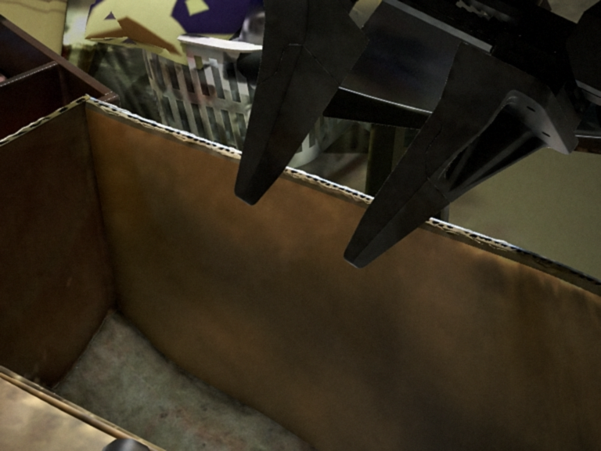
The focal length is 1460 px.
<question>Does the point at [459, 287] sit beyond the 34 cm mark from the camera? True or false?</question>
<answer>true</answer>
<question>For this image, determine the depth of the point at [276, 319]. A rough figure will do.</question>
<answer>57 cm</answer>
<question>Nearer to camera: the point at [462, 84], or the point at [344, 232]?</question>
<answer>the point at [462, 84]</answer>
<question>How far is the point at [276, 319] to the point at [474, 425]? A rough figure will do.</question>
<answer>9 cm</answer>
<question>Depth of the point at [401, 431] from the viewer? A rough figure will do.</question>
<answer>55 cm</answer>
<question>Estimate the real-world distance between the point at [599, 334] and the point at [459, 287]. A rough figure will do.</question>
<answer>5 cm</answer>
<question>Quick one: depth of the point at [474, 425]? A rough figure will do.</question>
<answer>52 cm</answer>
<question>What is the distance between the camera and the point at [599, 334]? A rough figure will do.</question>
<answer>46 cm</answer>
